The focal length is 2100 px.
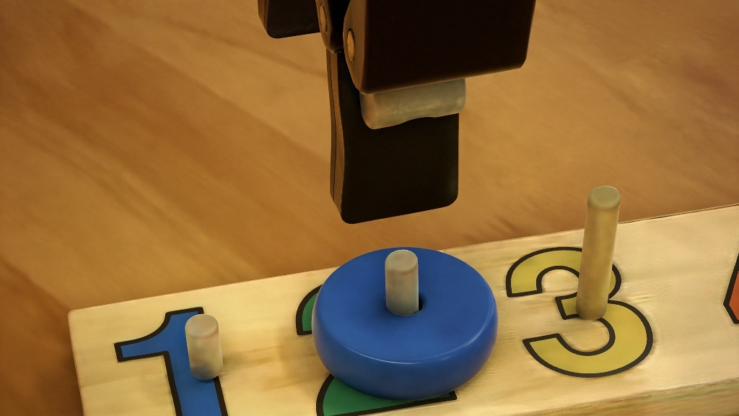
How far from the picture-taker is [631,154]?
1.647ft

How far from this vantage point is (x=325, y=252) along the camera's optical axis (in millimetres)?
475

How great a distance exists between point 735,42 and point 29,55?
0.182 metres

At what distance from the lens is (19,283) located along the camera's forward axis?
46.8 centimetres

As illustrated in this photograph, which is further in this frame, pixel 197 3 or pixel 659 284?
pixel 197 3

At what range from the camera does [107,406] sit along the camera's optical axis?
0.419m

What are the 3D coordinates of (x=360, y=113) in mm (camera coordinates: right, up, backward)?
(-2, 16, -355)

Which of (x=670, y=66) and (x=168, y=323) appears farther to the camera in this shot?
(x=670, y=66)

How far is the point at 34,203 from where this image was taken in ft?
1.608

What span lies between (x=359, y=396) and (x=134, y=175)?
0.344 ft

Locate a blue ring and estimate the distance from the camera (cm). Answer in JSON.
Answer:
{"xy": [436, 339], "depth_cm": 41.8}

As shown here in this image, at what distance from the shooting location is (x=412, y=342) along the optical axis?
417 mm

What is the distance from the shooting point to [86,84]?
528mm

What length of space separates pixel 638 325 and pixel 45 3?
0.203 m

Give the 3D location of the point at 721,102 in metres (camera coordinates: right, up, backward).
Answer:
(0.087, 0.026, -0.518)

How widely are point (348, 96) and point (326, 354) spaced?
0.276 ft

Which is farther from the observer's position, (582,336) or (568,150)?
(568,150)

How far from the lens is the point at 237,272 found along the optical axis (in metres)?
0.470
